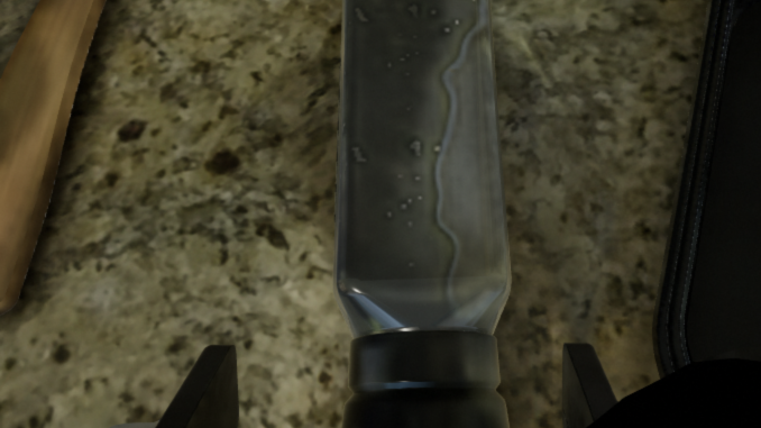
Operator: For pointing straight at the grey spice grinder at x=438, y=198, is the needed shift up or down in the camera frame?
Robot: up
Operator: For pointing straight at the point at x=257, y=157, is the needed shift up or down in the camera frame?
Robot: up
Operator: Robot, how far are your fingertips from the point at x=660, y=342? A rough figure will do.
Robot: 8cm
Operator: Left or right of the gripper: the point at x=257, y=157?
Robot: left
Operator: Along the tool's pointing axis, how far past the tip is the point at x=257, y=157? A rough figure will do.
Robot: 11cm
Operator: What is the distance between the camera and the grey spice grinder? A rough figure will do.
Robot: 21cm
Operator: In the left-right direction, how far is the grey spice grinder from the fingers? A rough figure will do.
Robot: 1cm to the right
